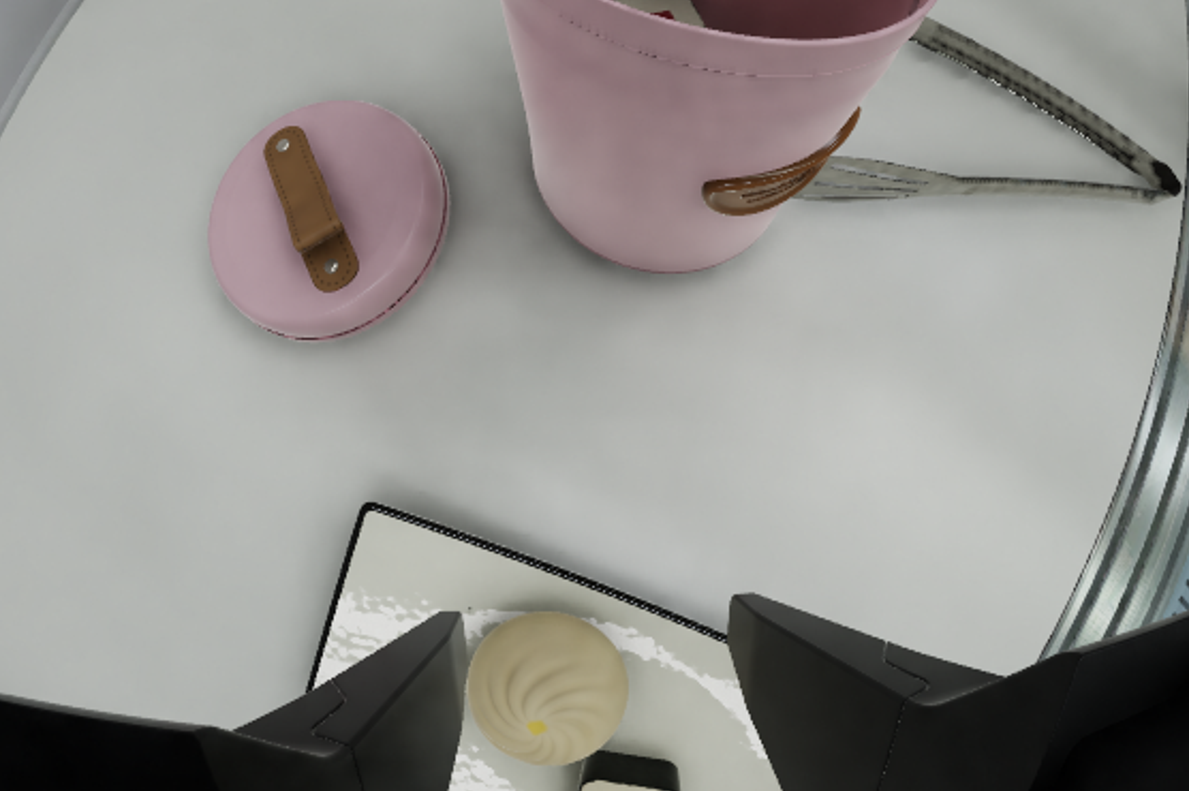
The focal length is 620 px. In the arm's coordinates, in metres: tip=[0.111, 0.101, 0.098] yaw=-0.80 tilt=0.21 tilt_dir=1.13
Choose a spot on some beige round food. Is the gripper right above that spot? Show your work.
Beige round food: at (557, 670)
Where the gripper would land: (594, 526)
Offset right in the image ≈ -0.014 m
Offset up in the image ≈ -0.042 m
Image right, in the arm's axes = (cos(yaw), sin(yaw)) = (cos(-0.80), sin(-0.80)) = (0.697, -0.717)
Image up, in the arm's axes = (-sin(yaw), cos(yaw)) = (0.717, 0.697)
Move = offset right × image right + offset up × image up = -0.014 × (0.697, -0.717) + (-0.042) × (0.717, 0.697) = (-0.040, -0.019) m
Goal = tip + move = (0.111, 0.101) + (-0.040, -0.019) = (0.071, 0.082) m
Distance to move = √((-0.040)² + (-0.019)²) = 0.044 m
Lined up (within 0.02 m)? 0.044 ≥ 0.02, so no
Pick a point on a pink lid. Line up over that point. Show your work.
Pink lid: at (287, 212)
Where the gripper would land: (594, 526)
Offset right in the image ≈ -0.114 m
Offset up in the image ≈ 0.133 m
Image right, in the arm's axes = (cos(yaw), sin(yaw)) = (cos(-0.80), sin(-0.80)) = (0.697, -0.717)
Image up, in the arm's axes = (-sin(yaw), cos(yaw)) = (0.717, 0.697)
Move = offset right × image right + offset up × image up = -0.114 × (0.697, -0.717) + 0.133 × (0.717, 0.697) = (0.016, 0.174) m
Goal = tip + move = (0.111, 0.101) + (0.016, 0.174) = (0.127, 0.275) m
Distance to move = √(0.016² + 0.174²) = 0.175 m
Lined up to begin with (within 0.02 m)? 0.175 ≥ 0.02, so no
